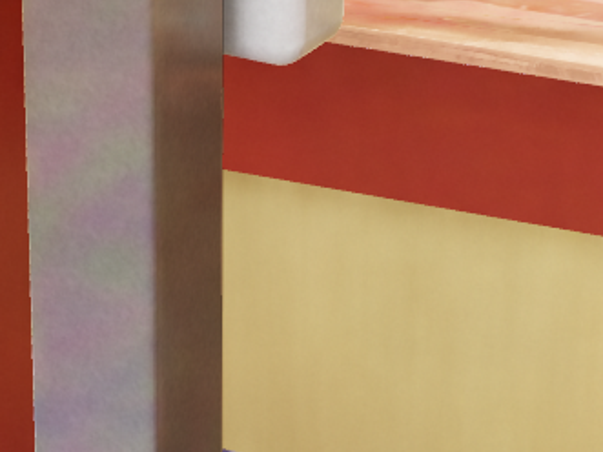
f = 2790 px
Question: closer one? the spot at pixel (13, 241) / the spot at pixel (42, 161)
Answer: spot at pixel (42, 161)

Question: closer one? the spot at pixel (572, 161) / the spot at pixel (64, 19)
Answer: spot at pixel (64, 19)

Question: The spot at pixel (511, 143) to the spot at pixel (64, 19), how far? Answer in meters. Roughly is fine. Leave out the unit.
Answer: 1.2

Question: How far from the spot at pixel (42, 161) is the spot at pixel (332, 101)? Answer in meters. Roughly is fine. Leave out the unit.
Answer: 1.1

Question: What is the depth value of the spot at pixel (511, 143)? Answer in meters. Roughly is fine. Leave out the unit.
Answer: 3.0

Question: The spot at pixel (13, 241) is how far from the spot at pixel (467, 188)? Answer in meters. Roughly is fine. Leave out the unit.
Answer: 0.5

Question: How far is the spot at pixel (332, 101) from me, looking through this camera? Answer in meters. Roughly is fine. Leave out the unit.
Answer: 3.0

